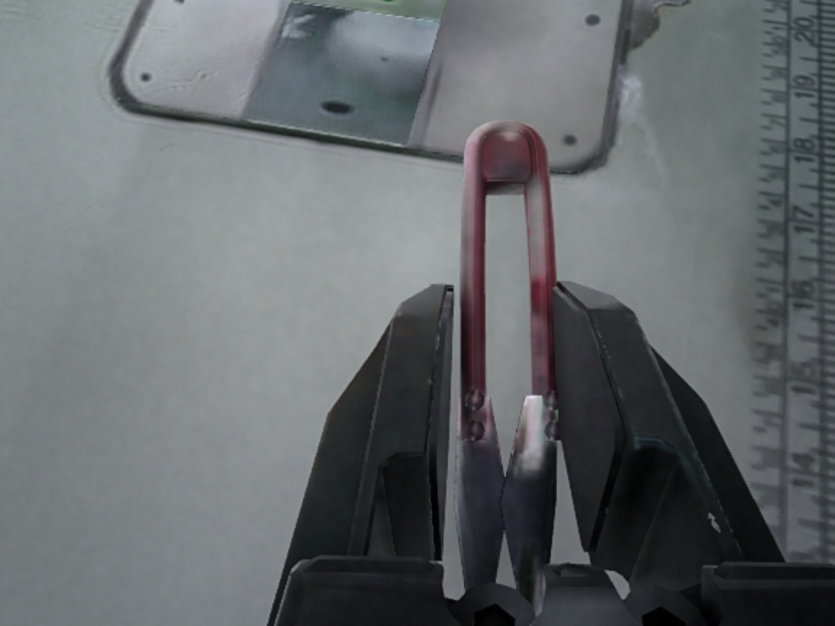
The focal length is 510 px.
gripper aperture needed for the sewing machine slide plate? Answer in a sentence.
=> For the sewing machine slide plate, the width is 58 millimeters.
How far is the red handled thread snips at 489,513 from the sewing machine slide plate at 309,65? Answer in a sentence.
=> The red handled thread snips at 489,513 and the sewing machine slide plate at 309,65 are 165 millimeters apart.
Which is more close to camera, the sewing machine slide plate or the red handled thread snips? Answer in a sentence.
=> Between the sewing machine slide plate and the red handled thread snips, the one more in the foreground is the red handled thread snips.
